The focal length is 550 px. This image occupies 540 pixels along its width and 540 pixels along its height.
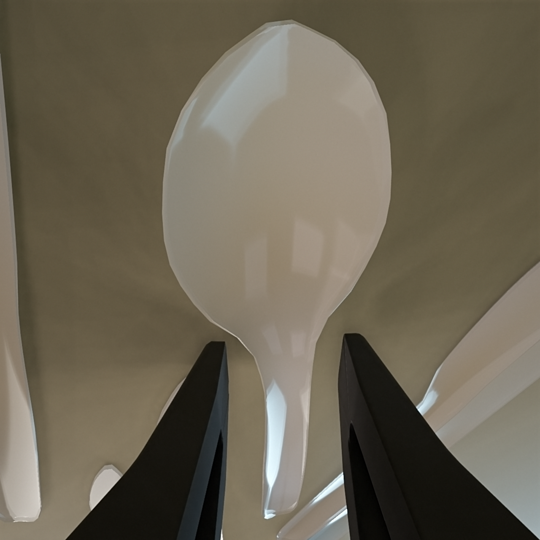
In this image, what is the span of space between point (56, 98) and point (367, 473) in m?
0.070

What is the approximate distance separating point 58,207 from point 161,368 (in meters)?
0.042

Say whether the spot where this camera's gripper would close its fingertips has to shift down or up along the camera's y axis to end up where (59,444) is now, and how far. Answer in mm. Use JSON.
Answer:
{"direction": "down", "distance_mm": 23}

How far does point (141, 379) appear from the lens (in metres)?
0.111

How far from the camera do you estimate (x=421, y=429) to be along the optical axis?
0.068m

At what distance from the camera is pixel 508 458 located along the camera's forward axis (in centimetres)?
16.1

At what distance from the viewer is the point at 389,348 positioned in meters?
0.113

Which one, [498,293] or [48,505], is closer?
[498,293]

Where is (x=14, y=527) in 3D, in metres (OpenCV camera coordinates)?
(-0.071, 0.072, 0.153)

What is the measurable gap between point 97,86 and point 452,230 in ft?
0.193

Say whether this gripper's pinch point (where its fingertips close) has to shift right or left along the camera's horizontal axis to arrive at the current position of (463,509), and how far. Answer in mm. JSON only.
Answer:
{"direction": "right", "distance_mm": 17}

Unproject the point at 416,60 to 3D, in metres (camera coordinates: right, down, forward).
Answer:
(0.018, -0.026, 0.069)

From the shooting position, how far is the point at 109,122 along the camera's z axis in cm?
7.0

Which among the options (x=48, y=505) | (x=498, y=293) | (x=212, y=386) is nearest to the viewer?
(x=212, y=386)

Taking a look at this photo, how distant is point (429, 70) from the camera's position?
70 mm

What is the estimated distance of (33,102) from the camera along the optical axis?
0.067 metres

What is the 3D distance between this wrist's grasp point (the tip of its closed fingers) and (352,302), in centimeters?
1.7

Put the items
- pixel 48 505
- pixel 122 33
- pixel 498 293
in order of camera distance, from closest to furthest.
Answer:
pixel 122 33 < pixel 498 293 < pixel 48 505

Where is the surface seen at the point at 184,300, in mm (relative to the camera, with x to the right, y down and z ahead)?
(-15, 5, 95)

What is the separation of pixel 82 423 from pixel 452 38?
0.103m

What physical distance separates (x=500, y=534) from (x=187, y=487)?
3.3 cm

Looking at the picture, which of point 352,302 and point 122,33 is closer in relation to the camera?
point 122,33

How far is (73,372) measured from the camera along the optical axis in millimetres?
106

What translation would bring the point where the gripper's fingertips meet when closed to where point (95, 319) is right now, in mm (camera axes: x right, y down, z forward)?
(-33, -8, -5)

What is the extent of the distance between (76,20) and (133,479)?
52 millimetres

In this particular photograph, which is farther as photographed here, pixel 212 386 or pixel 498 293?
pixel 498 293

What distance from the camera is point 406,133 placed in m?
0.077
